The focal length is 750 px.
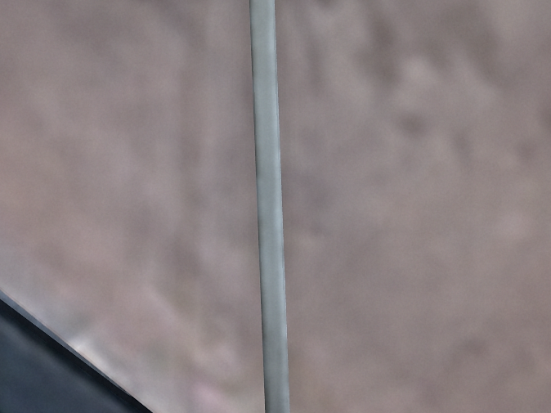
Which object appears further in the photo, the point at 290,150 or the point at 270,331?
the point at 290,150

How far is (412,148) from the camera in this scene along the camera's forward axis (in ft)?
0.45

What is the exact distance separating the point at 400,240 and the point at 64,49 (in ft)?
0.24

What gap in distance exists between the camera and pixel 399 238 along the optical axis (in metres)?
0.14

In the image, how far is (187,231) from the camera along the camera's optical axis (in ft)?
0.48

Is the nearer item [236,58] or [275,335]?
[275,335]

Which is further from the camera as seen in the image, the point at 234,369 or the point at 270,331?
the point at 234,369

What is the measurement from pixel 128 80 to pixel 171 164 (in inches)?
0.68

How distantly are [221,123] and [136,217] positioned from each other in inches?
0.99

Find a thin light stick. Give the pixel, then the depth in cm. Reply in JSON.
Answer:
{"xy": [272, 172], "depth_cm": 10.7}

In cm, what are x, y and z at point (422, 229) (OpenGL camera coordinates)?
(2.8, -0.4, -14.1)

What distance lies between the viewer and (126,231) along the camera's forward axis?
14.6 centimetres

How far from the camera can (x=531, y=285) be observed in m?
0.14

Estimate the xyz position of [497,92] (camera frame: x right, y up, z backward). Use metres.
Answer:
(0.040, 0.020, -0.133)

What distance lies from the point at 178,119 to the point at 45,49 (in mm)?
27

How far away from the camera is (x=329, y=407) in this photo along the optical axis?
0.15m

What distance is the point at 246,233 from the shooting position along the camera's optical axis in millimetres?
144

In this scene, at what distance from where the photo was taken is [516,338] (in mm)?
146
